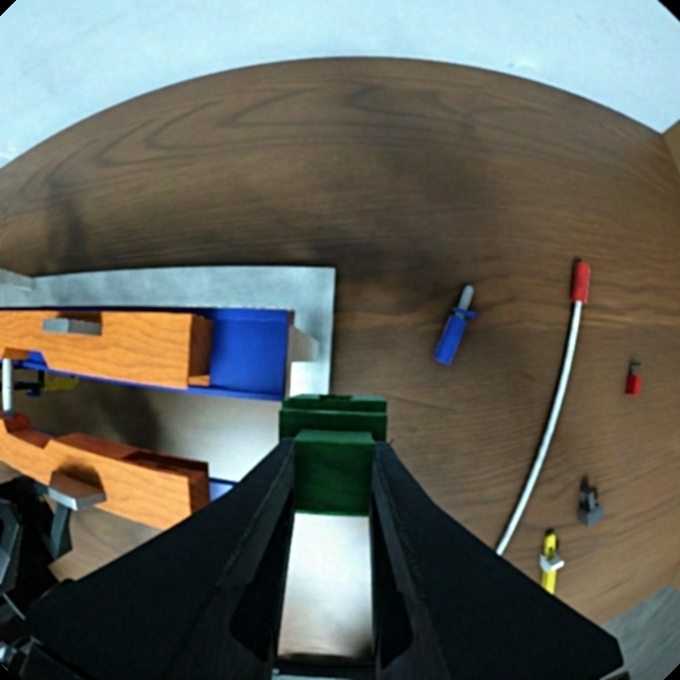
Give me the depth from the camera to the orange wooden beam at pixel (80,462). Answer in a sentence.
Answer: The estimated depth of the orange wooden beam at pixel (80,462) from the camera is 10.1 cm.
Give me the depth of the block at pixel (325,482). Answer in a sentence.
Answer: The estimated depth of the block at pixel (325,482) from the camera is 8.4 cm.
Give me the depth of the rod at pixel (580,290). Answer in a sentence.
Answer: The estimated depth of the rod at pixel (580,290) from the camera is 25.3 cm.
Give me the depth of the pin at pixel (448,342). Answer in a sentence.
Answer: The estimated depth of the pin at pixel (448,342) from the camera is 25.5 cm.
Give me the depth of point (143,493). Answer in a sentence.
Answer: The estimated depth of point (143,493) from the camera is 9.9 cm.
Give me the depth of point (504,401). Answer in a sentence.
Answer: The estimated depth of point (504,401) from the camera is 26.5 cm.
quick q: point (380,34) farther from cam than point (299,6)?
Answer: yep
